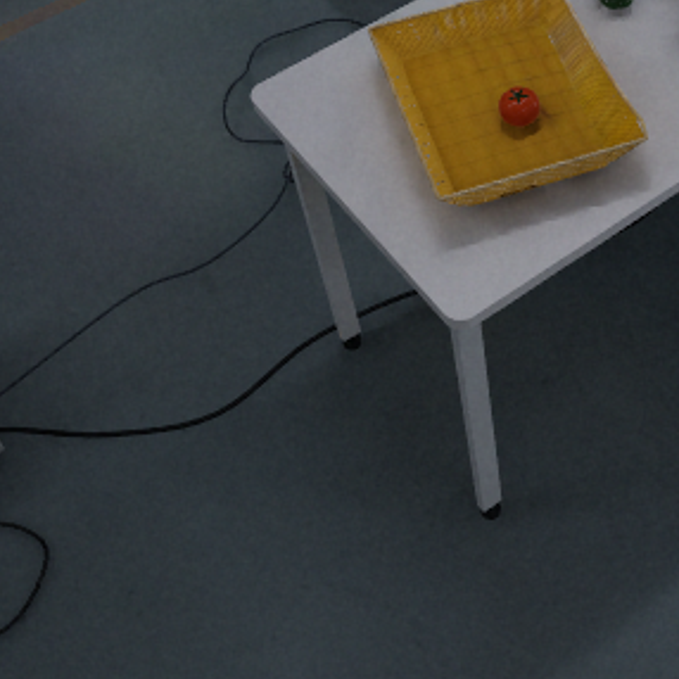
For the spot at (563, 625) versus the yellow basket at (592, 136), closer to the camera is the yellow basket at (592, 136).
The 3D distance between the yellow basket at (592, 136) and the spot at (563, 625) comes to 0.9 metres.
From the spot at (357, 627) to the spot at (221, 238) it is 1.0 metres.
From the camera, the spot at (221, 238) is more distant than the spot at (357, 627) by 0.6 metres.
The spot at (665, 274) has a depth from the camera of 2.6 metres.
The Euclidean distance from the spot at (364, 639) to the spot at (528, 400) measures 0.6 metres.
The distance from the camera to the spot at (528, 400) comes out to 2.5 metres.
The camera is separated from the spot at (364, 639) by 2.3 metres.
